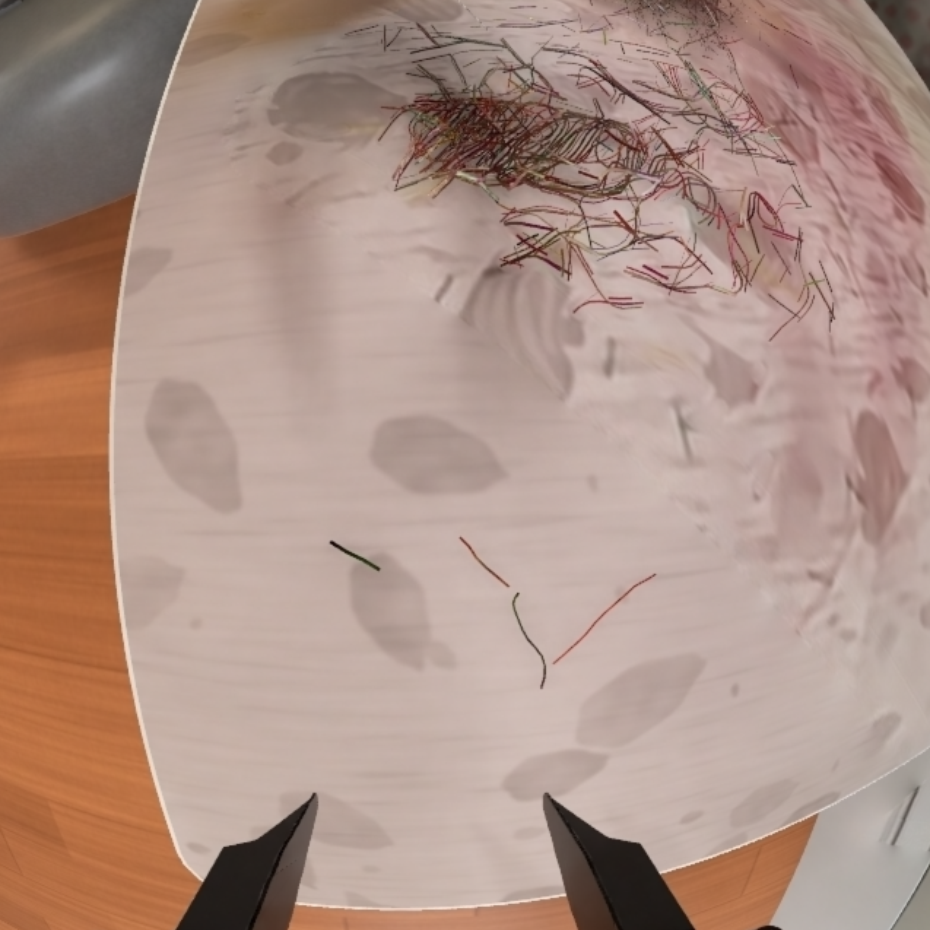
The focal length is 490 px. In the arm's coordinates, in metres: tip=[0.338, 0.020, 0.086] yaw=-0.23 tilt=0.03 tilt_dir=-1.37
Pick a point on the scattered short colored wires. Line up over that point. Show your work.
Scattered short colored wires: pixel (648, 177)
Going straight down, the gripper lands at: (425, 694)
Offset right in the image ≈ 0.099 m
Offset up in the image ≈ 0.216 m
Image right, in the arm's axes = (cos(yaw), sin(yaw)) = (cos(-0.23), sin(-0.23)) = (0.974, -0.228)
Image up, in the arm's axes = (-sin(yaw), cos(yaw)) = (0.228, 0.974)
Move = offset right * image right + offset up * image up = 0.099 * (0.974, -0.228) + 0.216 * (0.228, 0.974) = (0.146, 0.188) m
New position = tip + move = (0.338, 0.020) + (0.146, 0.188) = (0.484, 0.208) m
Length of the move = sqrt(0.146^2 + 0.188^2) = 0.238 m
Already lined up (within 0.02 m)? 0.238 >= 0.02, so no
